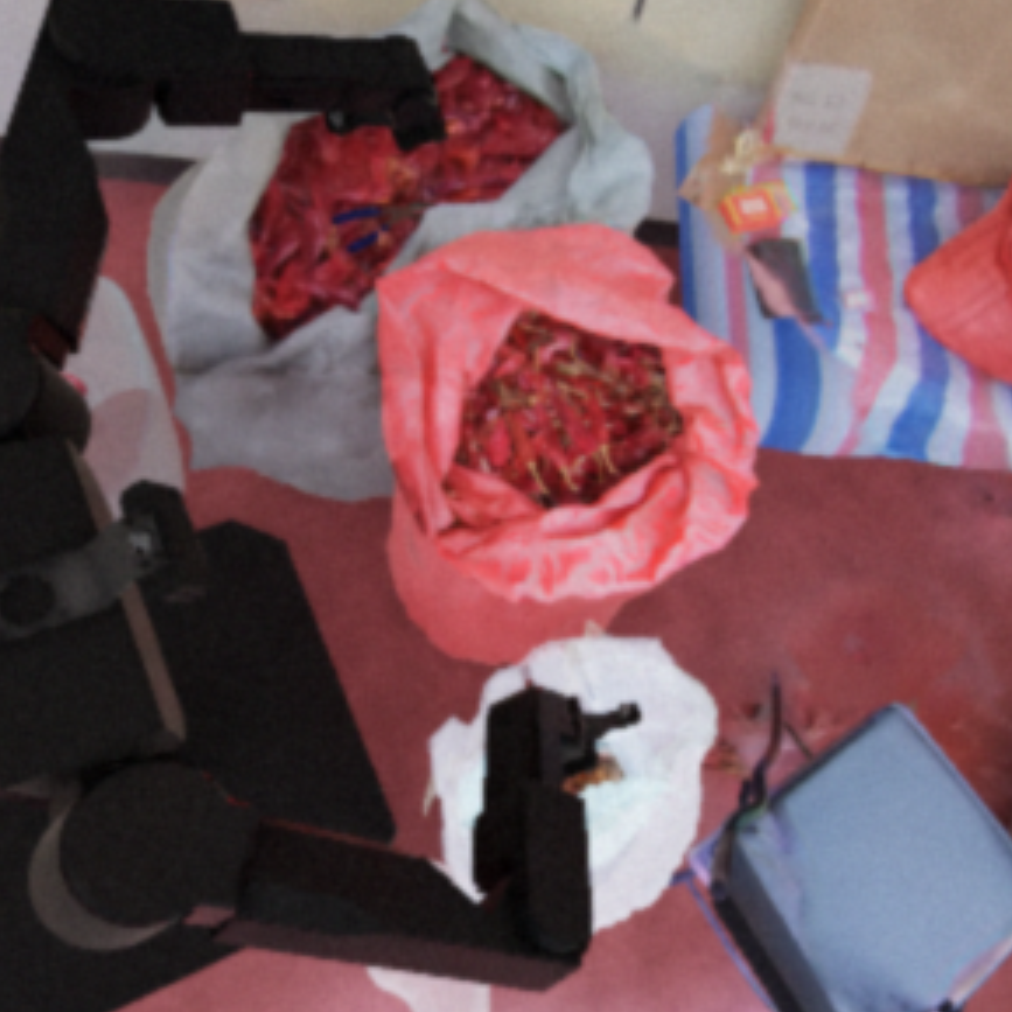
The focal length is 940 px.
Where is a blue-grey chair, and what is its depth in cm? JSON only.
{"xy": [863, 887], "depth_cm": 131.1}
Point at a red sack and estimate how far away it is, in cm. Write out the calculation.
Location: (593, 302)
Edges: (385, 451), (759, 436)
Apparent size = √((759 − 385)² + (451 − 436)²) = 374 px
Real size ≈ 49.5 cm
Distance = focal length × real size ÷ apparent size = 940 × 49.5 ÷ 374 = 124.4 cm
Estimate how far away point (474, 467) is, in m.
1.255
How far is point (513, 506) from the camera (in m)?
1.224
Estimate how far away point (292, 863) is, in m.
0.758
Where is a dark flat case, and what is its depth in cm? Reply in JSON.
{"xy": [768, 264], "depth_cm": 159.7}
